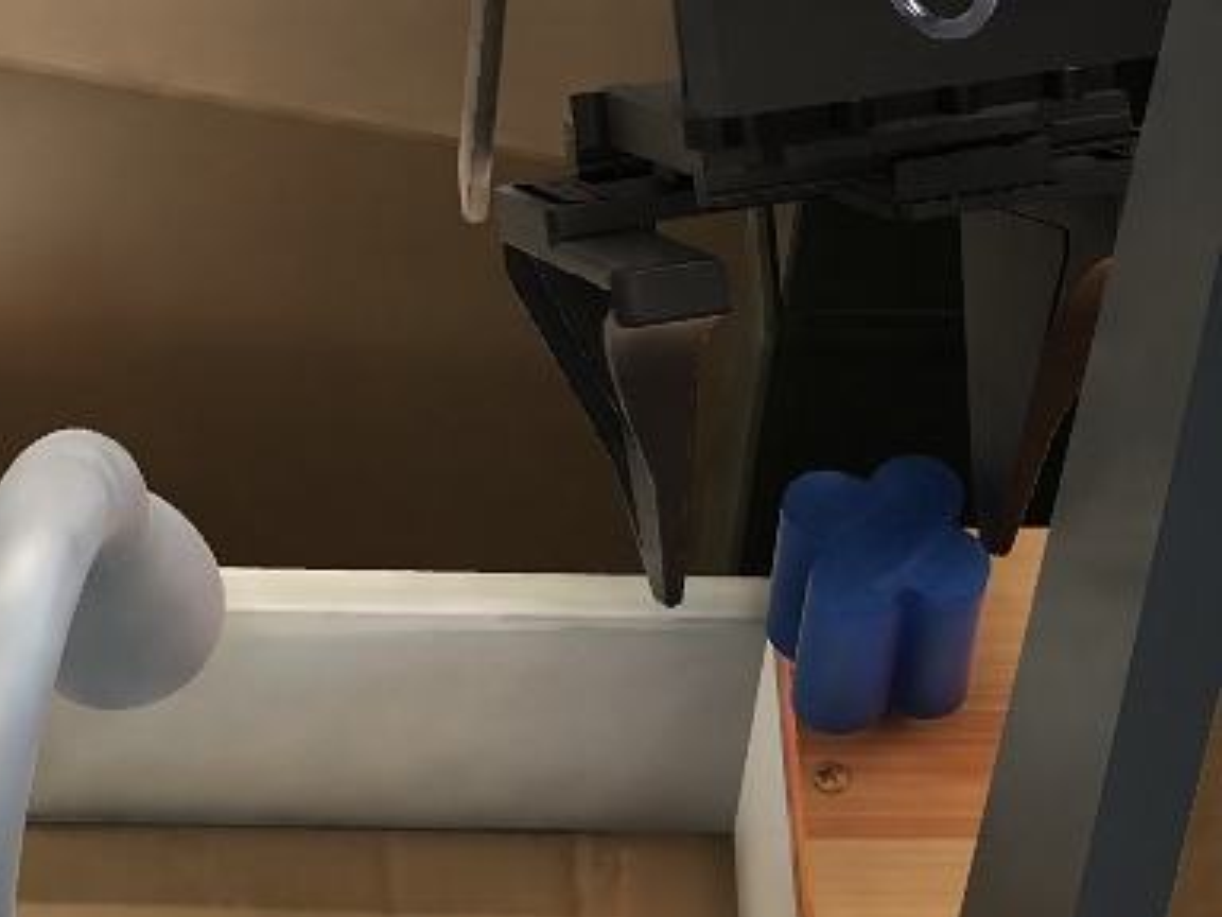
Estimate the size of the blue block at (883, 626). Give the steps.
Physical span ~ 4.9 cm
Opposite edges: (857, 478), (898, 712)
Span in pixels = sqrt((898 - 857)**2 + (712 - 478)**2) = 238 px
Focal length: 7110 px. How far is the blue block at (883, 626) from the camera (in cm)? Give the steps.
Depth = focal length * physical span / span in pixels = 7110 * 4.9 / 238 = 146.4 cm
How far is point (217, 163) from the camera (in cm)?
191.0
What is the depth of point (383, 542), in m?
2.026
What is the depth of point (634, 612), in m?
1.427
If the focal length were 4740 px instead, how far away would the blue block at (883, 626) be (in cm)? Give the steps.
Depth = focal length * physical span / span in pixels = 4740 * 4.9 / 238 = 97.6 cm
